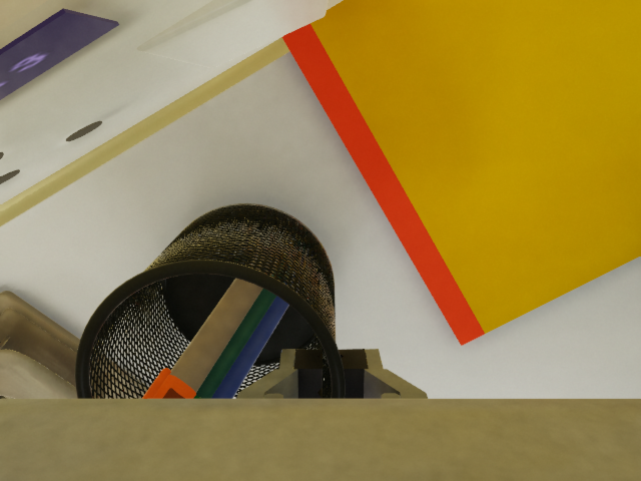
the highlighter at <211, 345> depth (from camera): 21 centimetres
the black mesh pen holder at <215, 251> vs pixel <597, 17> farther: pixel <597, 17>
depth of the green pen at <230, 355>: 22 centimetres
pixel <386, 407> distance from lens: 14 centimetres
distance from camera to the blue pen at <228, 382>: 21 centimetres
camera-to-pixel <531, 296> distance: 29 centimetres
